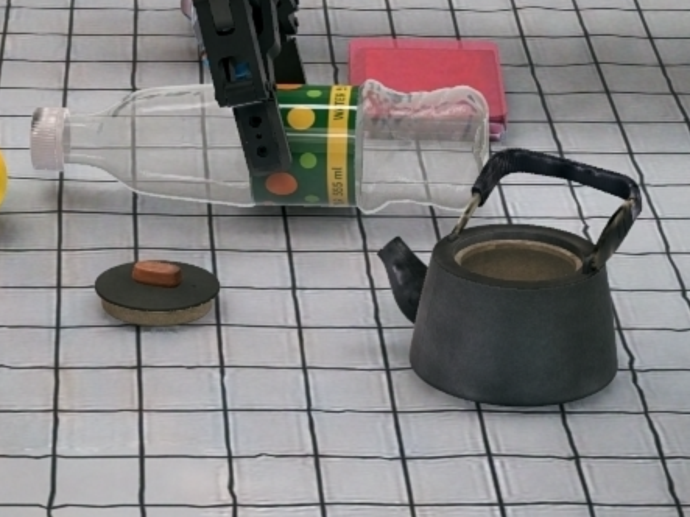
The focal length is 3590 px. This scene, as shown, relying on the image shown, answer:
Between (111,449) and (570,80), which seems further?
(570,80)

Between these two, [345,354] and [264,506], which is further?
[345,354]

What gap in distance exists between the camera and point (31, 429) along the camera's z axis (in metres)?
1.590

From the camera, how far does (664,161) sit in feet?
6.311

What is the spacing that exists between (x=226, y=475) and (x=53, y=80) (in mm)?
516

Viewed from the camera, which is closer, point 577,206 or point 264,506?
point 264,506

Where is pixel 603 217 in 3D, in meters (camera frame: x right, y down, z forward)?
(0.133, -0.021, 1.846)

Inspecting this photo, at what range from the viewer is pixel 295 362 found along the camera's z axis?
166.5cm

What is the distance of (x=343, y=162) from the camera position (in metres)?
1.801

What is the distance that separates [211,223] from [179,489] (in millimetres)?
307

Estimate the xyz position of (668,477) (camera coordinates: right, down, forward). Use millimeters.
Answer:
(141, 95, 1563)

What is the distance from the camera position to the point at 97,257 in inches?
69.84

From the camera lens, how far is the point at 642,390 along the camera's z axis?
1.648 meters

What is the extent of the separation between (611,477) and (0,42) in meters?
0.639

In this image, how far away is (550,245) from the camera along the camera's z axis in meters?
1.670

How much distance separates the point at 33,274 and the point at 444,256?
0.746ft

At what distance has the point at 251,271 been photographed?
1.764 m
